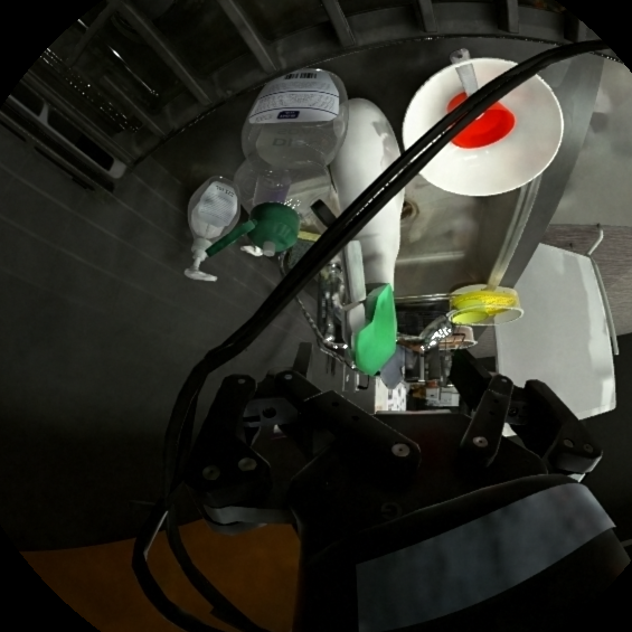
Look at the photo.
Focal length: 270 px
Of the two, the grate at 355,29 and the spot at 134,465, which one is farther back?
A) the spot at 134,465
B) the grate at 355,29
A
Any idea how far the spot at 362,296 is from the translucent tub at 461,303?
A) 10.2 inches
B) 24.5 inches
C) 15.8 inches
B
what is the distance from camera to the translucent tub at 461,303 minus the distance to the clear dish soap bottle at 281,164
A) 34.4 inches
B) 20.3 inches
B
